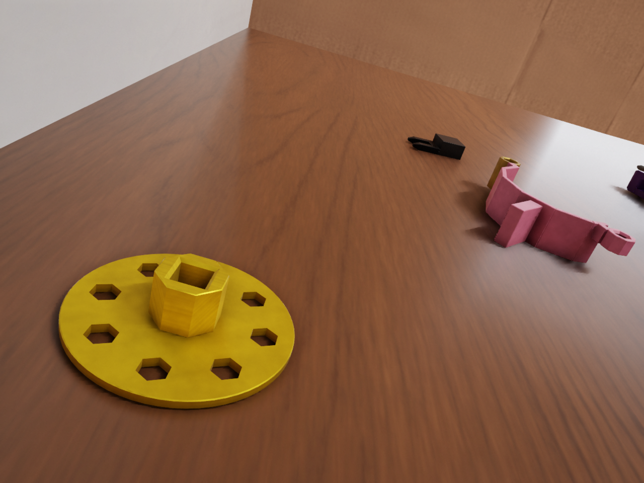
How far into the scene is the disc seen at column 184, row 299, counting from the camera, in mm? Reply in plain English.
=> The depth is 144 mm.
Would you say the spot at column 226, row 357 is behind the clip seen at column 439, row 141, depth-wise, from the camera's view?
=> No.
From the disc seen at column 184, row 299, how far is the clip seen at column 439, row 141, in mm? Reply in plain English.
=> roughly 318 mm
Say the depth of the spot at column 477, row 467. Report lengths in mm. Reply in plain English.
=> It's 142 mm away.
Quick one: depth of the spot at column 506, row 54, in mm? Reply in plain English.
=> 749 mm.
